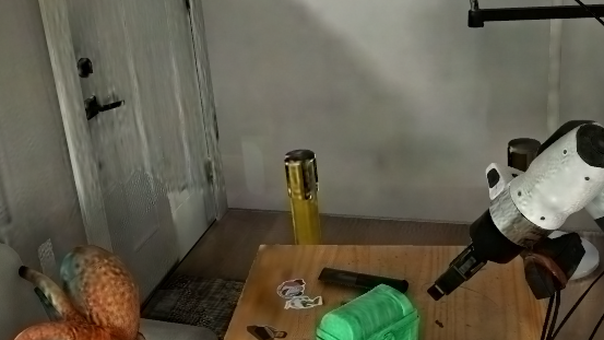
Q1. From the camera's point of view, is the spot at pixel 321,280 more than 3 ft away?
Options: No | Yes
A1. Yes

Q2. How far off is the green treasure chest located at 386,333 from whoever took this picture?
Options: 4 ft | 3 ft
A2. 4 ft

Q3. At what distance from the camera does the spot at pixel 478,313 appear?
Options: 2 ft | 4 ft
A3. 4 ft

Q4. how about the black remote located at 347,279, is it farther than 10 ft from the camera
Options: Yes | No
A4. No

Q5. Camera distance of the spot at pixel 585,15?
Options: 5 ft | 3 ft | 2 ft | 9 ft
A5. 5 ft

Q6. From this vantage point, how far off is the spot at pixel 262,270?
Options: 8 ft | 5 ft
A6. 5 ft

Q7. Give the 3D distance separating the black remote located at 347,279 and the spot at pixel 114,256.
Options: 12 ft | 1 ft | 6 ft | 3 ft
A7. 3 ft

